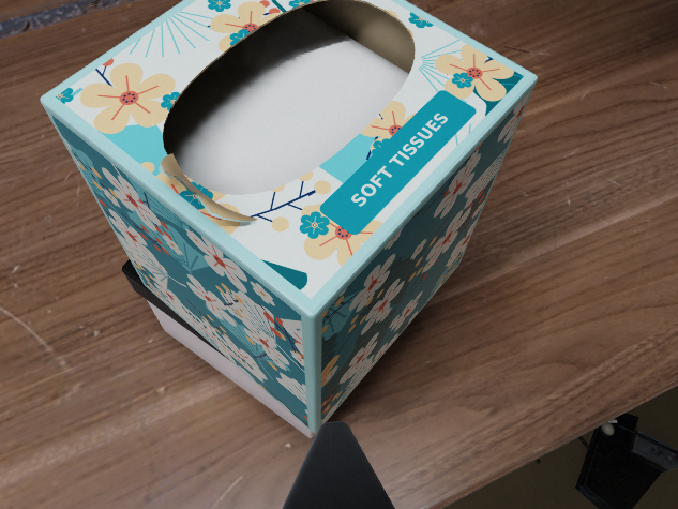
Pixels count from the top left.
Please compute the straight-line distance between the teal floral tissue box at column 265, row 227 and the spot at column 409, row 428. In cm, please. 22.4
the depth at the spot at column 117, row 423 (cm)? 35.1
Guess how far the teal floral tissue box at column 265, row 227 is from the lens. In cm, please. 16.7
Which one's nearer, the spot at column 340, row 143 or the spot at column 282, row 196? spot at column 282, row 196
